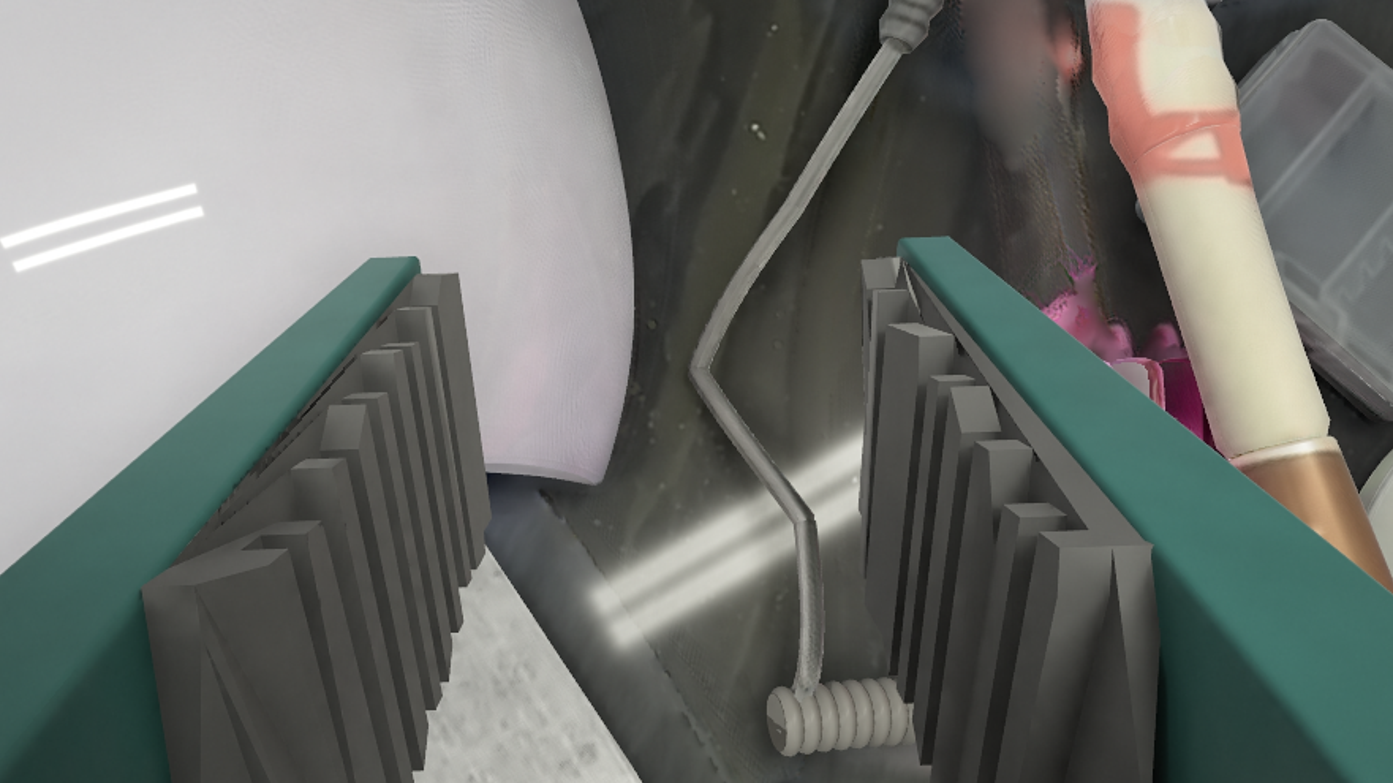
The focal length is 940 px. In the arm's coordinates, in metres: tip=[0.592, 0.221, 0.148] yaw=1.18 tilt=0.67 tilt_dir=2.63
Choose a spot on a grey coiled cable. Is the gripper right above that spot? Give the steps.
Grey coiled cable: pixel (840, 726)
Going straight down, the gripper lands at: (625, 509)
Offset right in the picture ≈ 0.033 m
Offset up in the picture ≈ -0.037 m
Picture right, in the arm's axes = (cos(yaw), sin(yaw)) = (cos(1.18), sin(1.18)) = (0.381, 0.925)
Picture up, in the arm's axes = (-sin(yaw), cos(yaw)) = (-0.925, 0.381)
Move = offset right × picture right + offset up × picture up = 0.033 × (0.381, 0.925) + (-0.037) × (-0.925, 0.381) = (0.047, 0.016) m
Target = tip + move = (0.592, 0.221) + (0.047, 0.016) = (0.639, 0.237) m
Length of the move = √(0.047² + 0.016²) = 0.050 m
Lined up (within 0.02 m)? 0.050 ≥ 0.02, so no
